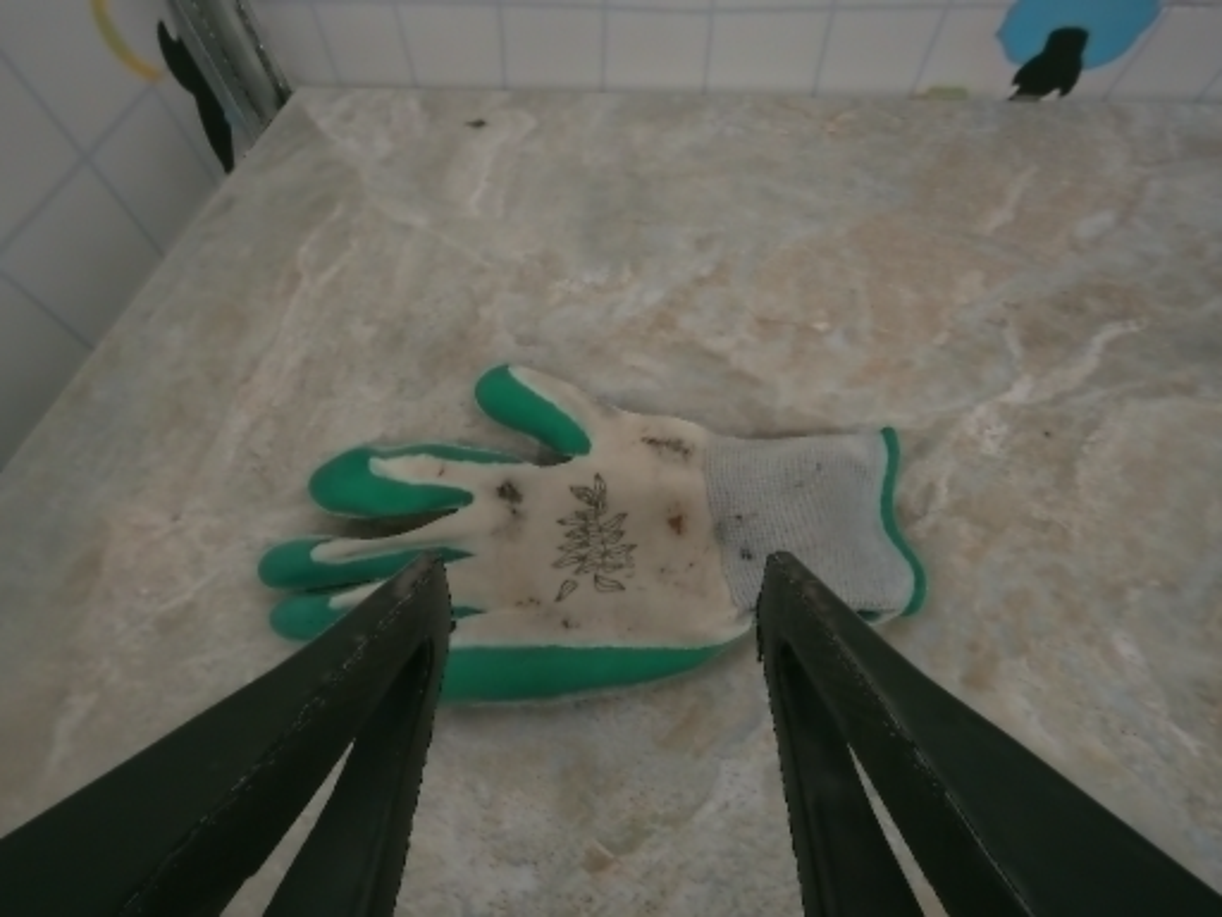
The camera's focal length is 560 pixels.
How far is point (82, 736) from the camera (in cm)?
18.3
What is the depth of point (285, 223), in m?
0.320
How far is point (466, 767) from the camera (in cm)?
17.4
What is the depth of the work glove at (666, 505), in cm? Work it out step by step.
Actual size ≈ 22.2 cm
Edge pixels: (267, 587), (899, 458)
Apparent size = sqrt((899 - 267)^2 + (587 - 458)^2) = 645 px
Distance = focal length * actual size / apparent size = 560 * 22.2 / 645 = 19.3 cm
